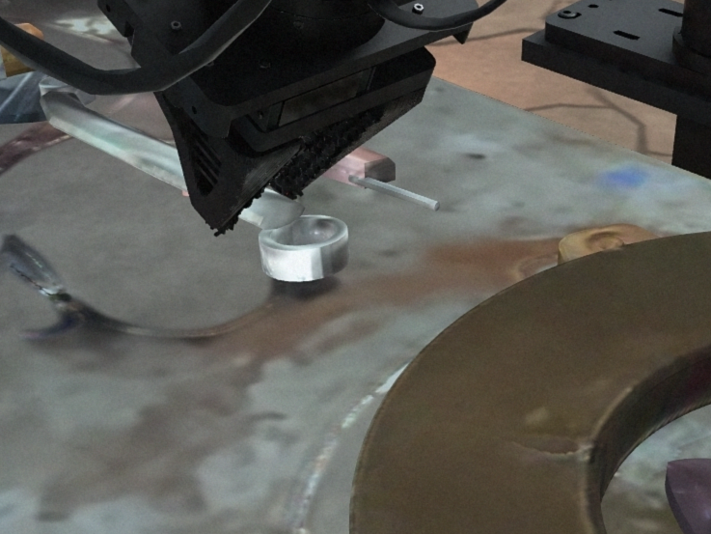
depth at the surface at x=569, y=322 ... 50 cm.
nearer of the surface at x=184, y=80 and the surface at x=205, y=182 ... The surface at x=184, y=80.
true distance the surface at x=176, y=64 to the silver wrench located at x=296, y=247 ... 17 cm.
est. distance the surface at x=69, y=90 to the surface at x=184, y=80 ... 20 cm.
